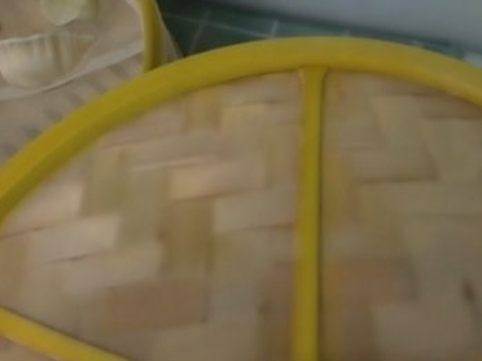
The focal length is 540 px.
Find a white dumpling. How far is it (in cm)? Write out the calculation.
Pixel: (25, 65)
Endpoints: (41, 33), (50, 83)
Size in the image = √((50 − 41)² + (83 − 33)²) = 51 px
Actual size ≈ 2.8 cm
Depth = focal length × actual size / size in the image = 540 × 2.8 / 51 = 29.6 cm
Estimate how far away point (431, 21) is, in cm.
33.5
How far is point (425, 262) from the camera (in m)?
0.146
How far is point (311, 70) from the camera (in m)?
0.188
